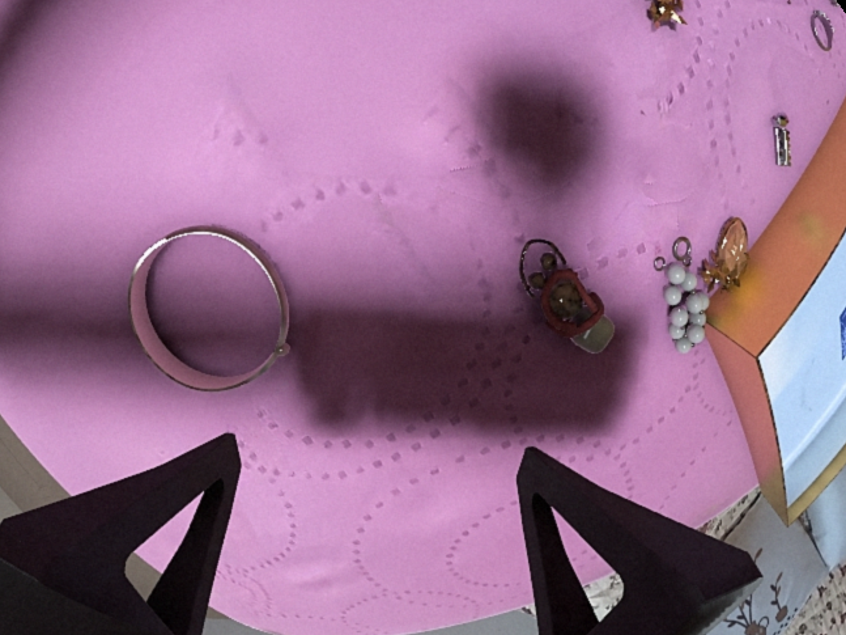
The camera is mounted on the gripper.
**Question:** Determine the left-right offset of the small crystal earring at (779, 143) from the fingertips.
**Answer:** Right 17.8 cm

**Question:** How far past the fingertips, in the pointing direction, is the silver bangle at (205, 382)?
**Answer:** 3.6 cm

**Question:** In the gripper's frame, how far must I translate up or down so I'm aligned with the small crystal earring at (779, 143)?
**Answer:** Up 12.2 cm

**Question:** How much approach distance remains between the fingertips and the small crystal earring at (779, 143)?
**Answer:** 3.6 cm

